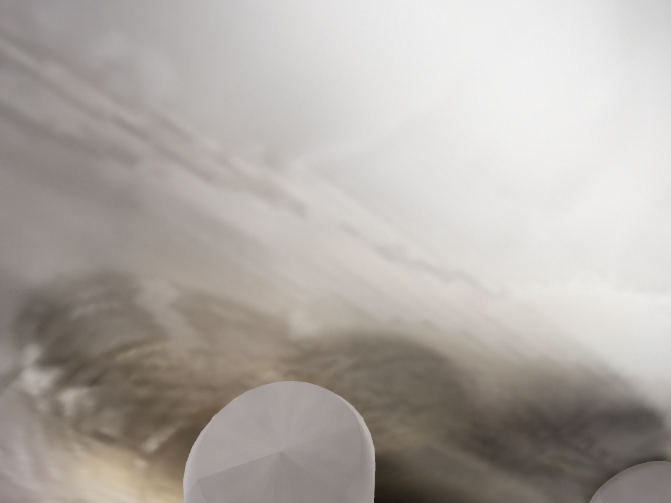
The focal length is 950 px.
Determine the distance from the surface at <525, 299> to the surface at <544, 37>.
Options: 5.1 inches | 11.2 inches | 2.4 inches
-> 2.4 inches
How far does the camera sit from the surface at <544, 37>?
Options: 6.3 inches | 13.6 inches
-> 6.3 inches
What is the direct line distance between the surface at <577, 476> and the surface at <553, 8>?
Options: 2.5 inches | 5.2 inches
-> 5.2 inches
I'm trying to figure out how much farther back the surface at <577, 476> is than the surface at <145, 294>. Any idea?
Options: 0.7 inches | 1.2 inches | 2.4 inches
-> 2.4 inches
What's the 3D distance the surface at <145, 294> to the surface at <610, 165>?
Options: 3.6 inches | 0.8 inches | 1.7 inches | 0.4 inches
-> 3.6 inches
